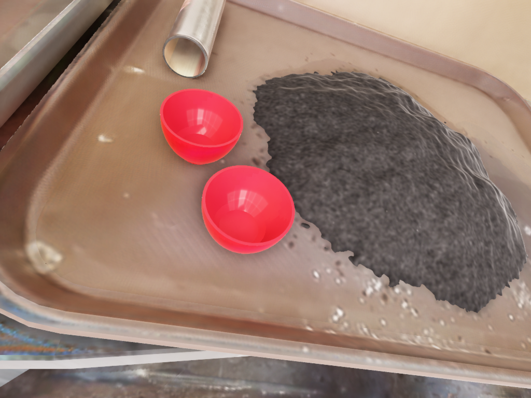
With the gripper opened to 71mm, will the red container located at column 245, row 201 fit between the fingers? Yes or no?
Yes

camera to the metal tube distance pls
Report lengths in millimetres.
~213mm

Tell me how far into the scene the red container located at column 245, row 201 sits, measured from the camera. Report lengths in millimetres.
~154mm

